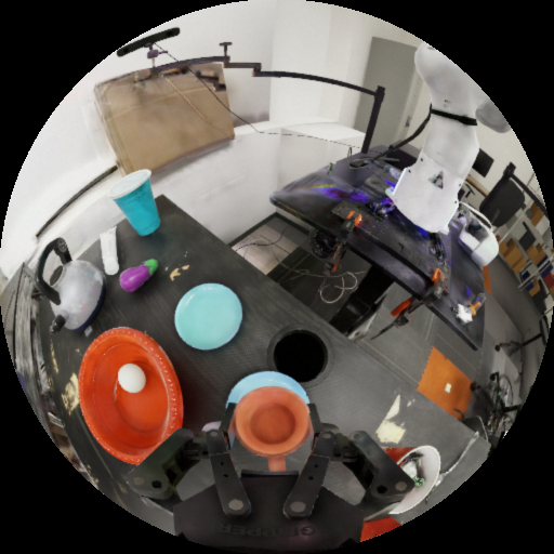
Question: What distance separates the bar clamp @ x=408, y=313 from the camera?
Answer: 30.6 centimeters

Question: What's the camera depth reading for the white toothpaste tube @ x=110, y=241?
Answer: 29.9 centimeters

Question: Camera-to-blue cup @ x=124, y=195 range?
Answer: 24.2 centimeters

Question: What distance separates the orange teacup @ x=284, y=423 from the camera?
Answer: 14.0 centimeters

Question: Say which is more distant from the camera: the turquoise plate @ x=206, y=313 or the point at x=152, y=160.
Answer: The point at x=152, y=160

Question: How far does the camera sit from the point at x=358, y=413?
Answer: 19.0 centimeters

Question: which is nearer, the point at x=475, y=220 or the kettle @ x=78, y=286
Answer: The kettle @ x=78, y=286

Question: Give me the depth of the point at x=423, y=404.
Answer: 18.7 centimeters

